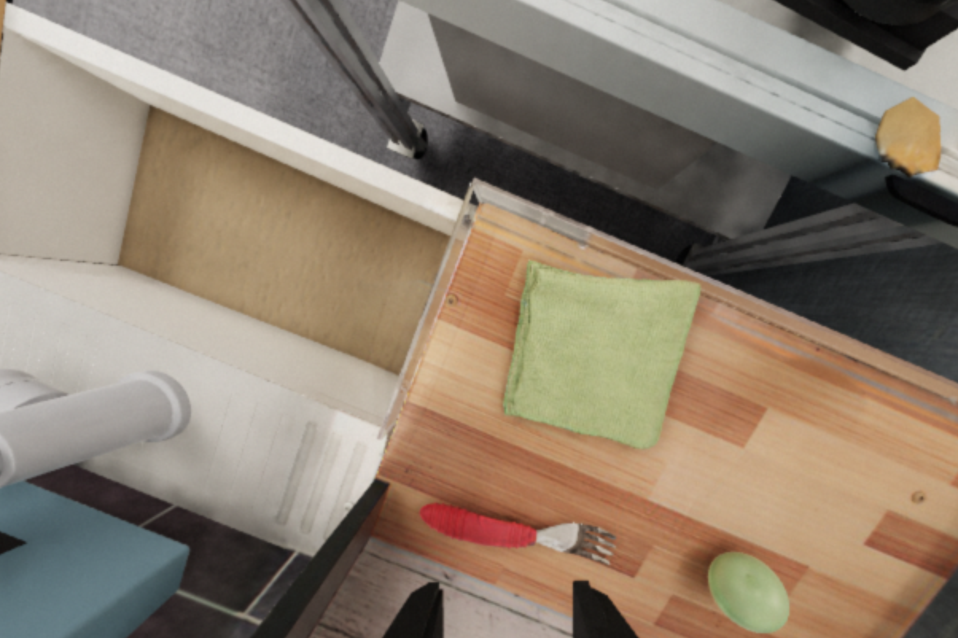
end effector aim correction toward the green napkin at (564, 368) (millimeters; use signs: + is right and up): 35, 85
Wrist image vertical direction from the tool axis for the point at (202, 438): up
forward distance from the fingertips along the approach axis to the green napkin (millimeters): 79
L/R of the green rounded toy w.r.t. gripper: right
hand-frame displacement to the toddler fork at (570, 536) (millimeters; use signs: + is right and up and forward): 44, -36, 99
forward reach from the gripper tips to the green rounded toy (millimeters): 63
